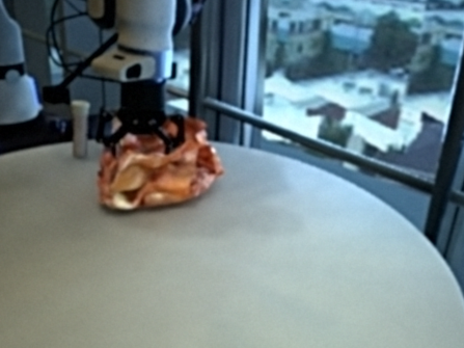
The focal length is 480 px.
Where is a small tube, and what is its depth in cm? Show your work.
Position in the image: (81, 136)
Opposite edges: (80, 114), (80, 158)
Size in pixels = 158 - 114 = 44 px
Physical size ≈ 9.4 cm
Distance = focal length * physical size / size in pixels = 480 * 9.4 / 44 = 102.5 cm
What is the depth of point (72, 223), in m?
0.775
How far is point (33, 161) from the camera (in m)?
0.962
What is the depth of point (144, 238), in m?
0.763
